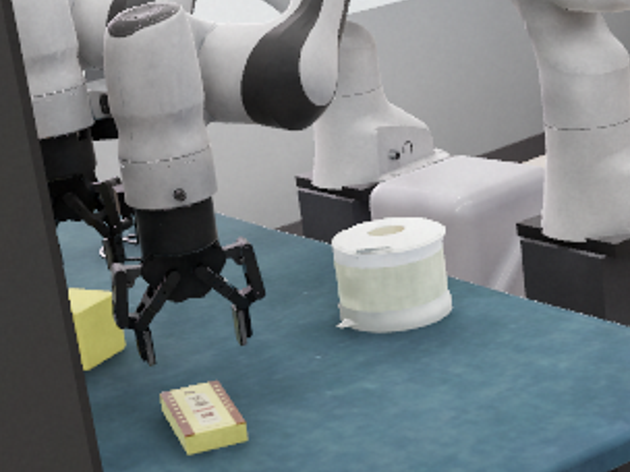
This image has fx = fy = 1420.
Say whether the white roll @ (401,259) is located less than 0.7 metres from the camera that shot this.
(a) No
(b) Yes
(a)
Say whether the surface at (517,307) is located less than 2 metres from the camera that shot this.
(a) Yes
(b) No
(a)
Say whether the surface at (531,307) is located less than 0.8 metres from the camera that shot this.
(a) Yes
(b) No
(b)
